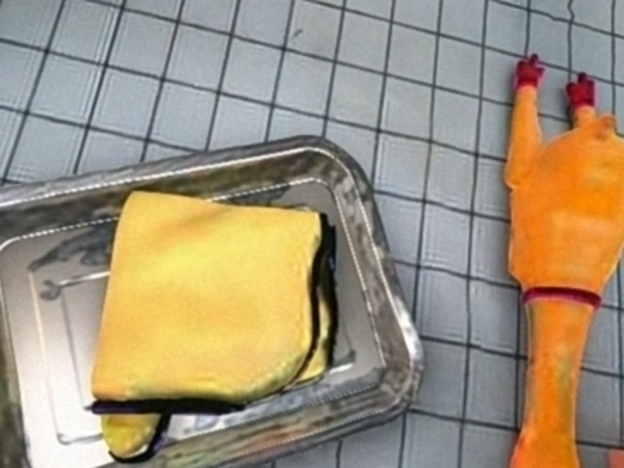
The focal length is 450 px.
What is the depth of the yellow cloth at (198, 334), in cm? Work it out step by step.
Physical size ≈ 13.3 cm
Endpoints: (101, 323), (335, 351)
Size in the image = √((335 − 101)² + (351 − 323)²) = 236 px
Depth = focal length × physical size ÷ size in the image = 450 × 13.3 ÷ 236 = 25.4 cm
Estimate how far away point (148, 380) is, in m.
0.23
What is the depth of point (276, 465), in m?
0.27
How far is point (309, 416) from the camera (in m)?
0.27
